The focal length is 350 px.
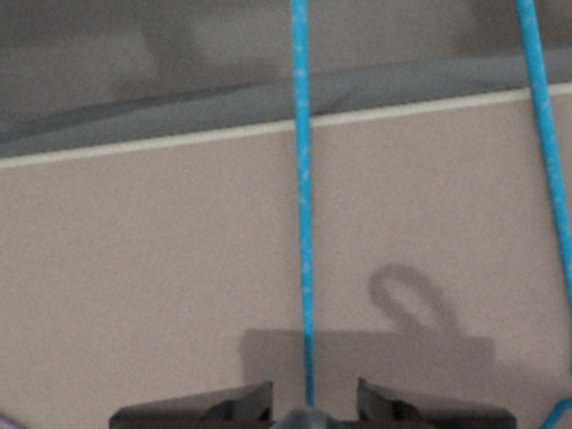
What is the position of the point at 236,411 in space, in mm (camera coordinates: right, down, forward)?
(-12, 51, 89)

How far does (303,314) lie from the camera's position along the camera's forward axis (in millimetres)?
133

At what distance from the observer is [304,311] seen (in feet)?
0.43

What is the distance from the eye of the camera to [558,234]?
4.35 inches

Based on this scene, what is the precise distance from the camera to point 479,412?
7.0cm

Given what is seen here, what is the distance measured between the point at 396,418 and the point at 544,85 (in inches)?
3.88

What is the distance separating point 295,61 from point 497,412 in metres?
0.10

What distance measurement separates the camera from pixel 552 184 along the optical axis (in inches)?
4.09

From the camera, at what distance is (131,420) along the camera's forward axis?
75mm

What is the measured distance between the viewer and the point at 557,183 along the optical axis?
10.3cm

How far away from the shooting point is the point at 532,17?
88mm

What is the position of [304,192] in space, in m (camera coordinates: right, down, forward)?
(0.007, -0.006, 0.113)

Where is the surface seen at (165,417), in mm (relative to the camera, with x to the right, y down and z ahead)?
(-25, 44, 76)

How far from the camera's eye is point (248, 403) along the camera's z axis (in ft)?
0.33

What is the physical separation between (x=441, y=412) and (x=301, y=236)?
0.217 feet
